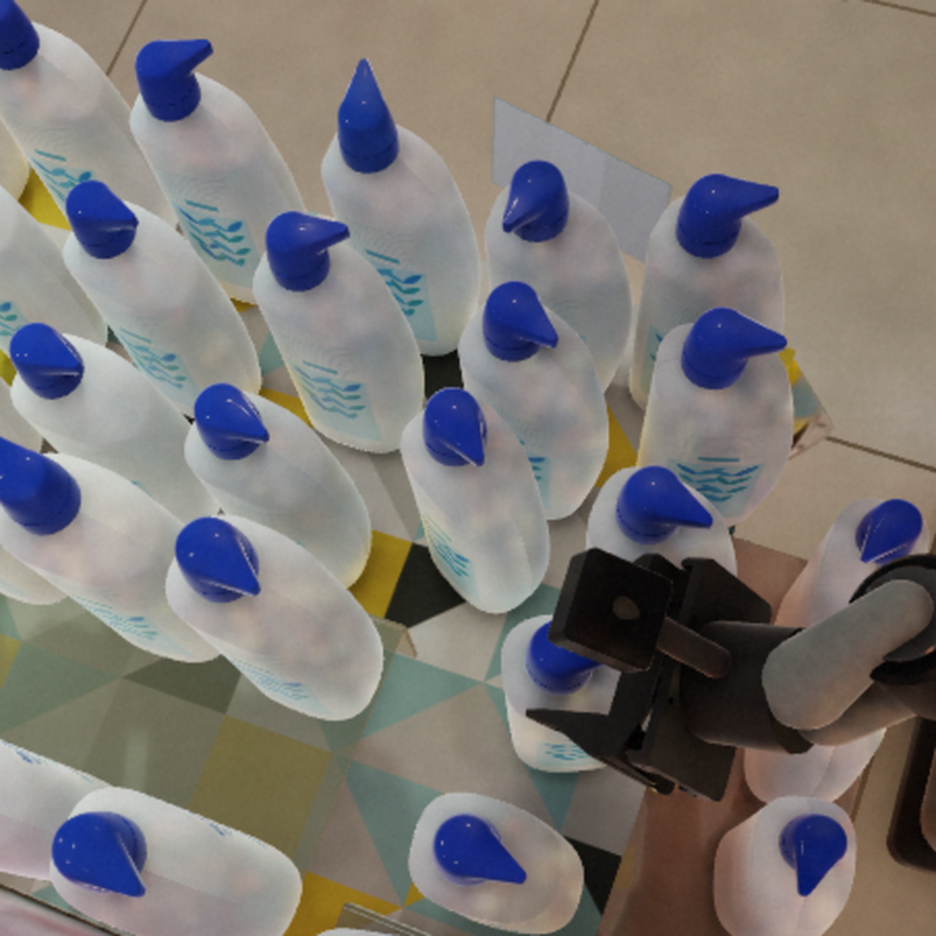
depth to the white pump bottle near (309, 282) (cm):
73.2
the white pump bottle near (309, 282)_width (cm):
8.7
